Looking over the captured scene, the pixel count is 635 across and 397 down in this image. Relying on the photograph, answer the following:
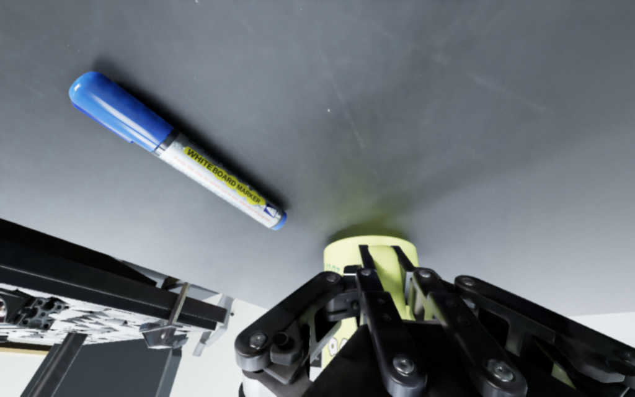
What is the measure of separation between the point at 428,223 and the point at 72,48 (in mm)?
233

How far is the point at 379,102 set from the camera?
111 millimetres

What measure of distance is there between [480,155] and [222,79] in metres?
0.145

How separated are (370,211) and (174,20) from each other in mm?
155

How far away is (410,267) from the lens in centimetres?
13.0

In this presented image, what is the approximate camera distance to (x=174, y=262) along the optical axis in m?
0.273

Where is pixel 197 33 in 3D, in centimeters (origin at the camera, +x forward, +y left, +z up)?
(9.2, 4.8, 6.6)

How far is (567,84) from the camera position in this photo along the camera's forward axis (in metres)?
0.102

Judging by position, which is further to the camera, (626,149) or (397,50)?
(626,149)

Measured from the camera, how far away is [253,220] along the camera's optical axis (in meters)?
0.196

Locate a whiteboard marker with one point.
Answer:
(176, 147)

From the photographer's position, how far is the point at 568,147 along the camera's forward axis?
128 mm

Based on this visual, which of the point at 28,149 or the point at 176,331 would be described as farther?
the point at 176,331

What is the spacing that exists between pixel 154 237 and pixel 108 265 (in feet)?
0.711

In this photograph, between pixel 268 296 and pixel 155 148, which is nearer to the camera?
pixel 155 148

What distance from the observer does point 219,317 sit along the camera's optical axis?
416 millimetres

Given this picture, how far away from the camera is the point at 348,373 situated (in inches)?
2.67

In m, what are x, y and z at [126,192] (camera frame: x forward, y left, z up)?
(0.172, 0.144, 0.004)
